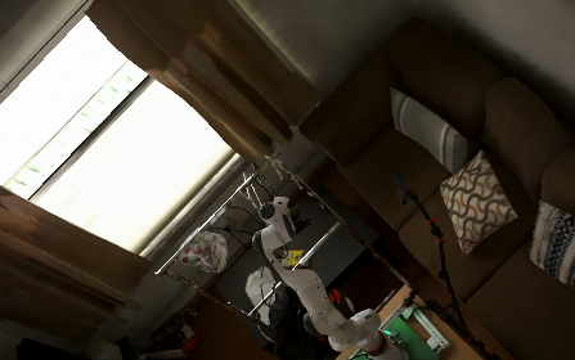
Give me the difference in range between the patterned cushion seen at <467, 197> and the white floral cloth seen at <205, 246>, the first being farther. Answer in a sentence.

Taking the white floral cloth seen at <205, 246> as the reference, the patterned cushion seen at <467, 197> is farther away by 52 cm.

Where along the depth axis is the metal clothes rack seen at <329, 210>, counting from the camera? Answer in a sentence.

From where the picture was taken, the metal clothes rack seen at <329, 210> is about 390 cm away.

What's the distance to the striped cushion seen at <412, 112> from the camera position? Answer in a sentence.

Measured from the camera, the striped cushion seen at <412, 112> is 438 cm away.

